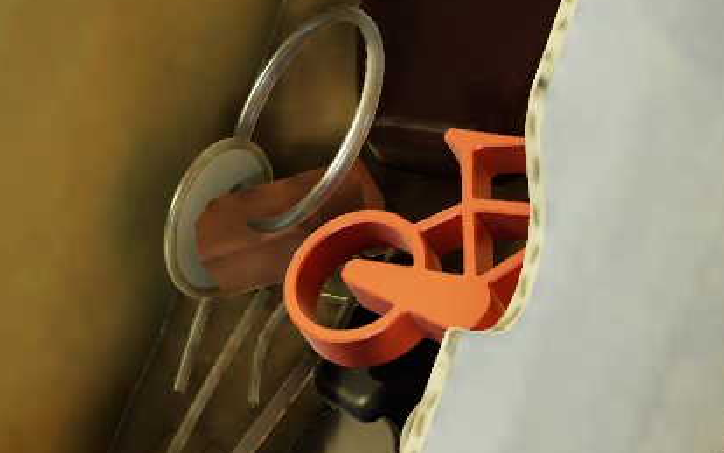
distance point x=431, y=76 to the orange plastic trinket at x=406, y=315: 4.8 cm.
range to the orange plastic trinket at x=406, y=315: 41.7 cm.
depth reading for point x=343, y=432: 42.9 cm.
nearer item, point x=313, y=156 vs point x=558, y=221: Point x=558, y=221.
